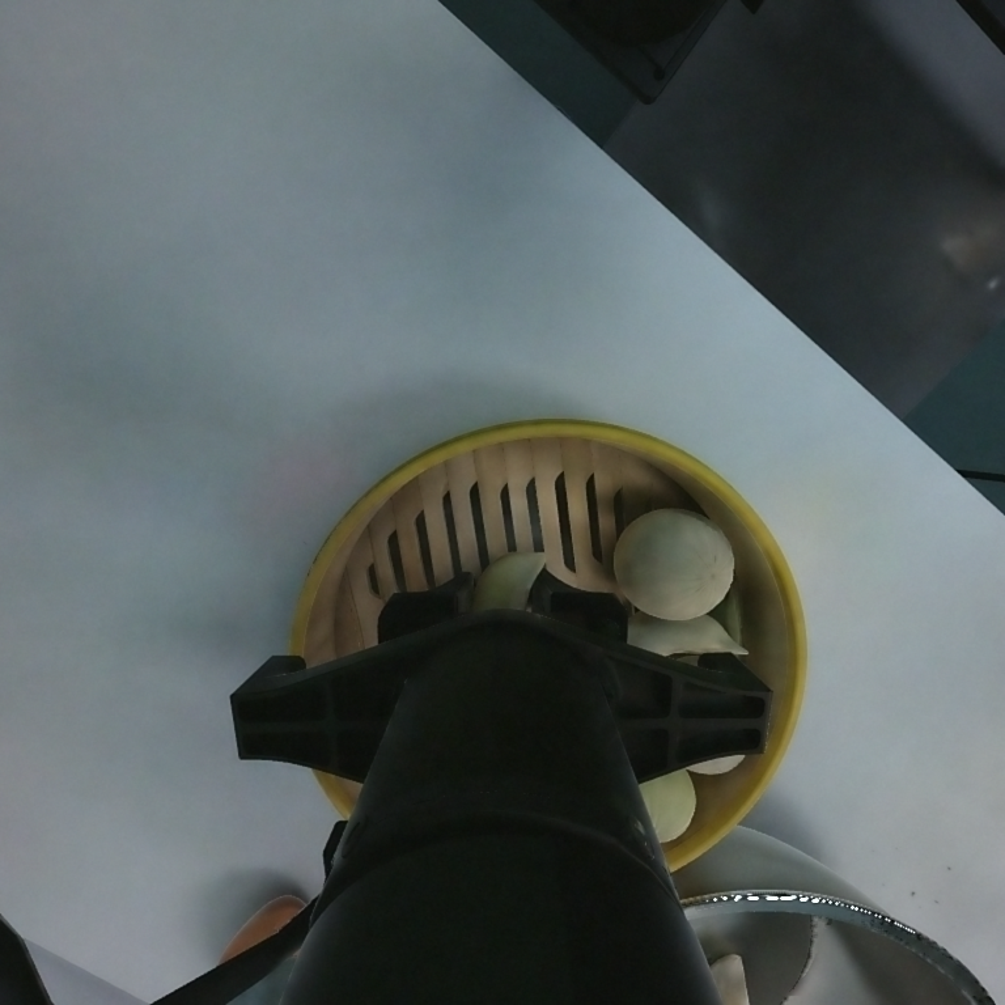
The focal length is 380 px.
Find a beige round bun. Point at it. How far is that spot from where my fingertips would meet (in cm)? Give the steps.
Where the fingertips would meet: pixel (504, 593), depth ~ 19.1 cm
Beige round bun: pixel (662, 545), depth ~ 15.5 cm
Ahead = object depth - fingertip depth = 15.5 - 19.1 = -3.6 cm
Right of the fingertips ~ 6.4 cm
Down from the fingertips ~ -2.8 cm
Straight-line distance = sqrt(ahead**2 + right**2 + down**2) = sqrt((-3.6)**2 + 6.4**2 + (-2.8)**2) = 7.9 cm
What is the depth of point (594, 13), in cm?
15.5
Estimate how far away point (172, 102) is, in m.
0.181
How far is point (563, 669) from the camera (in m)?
0.087
